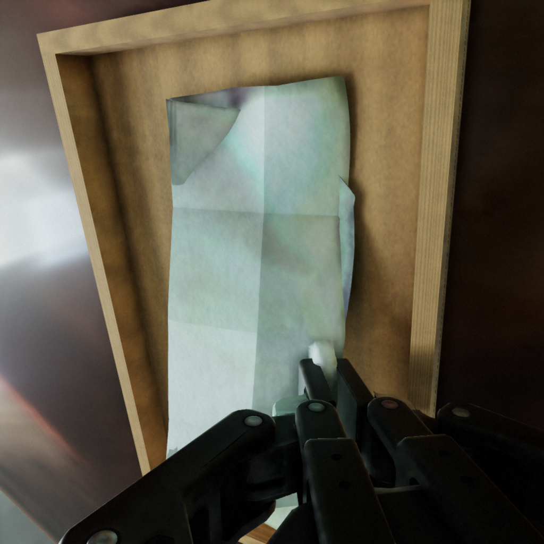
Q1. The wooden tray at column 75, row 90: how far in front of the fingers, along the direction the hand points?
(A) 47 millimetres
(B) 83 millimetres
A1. (A)

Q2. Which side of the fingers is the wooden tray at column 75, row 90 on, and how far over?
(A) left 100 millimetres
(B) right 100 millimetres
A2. (A)

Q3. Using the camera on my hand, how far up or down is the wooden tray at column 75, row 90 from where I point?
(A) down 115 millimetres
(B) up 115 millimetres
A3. (B)

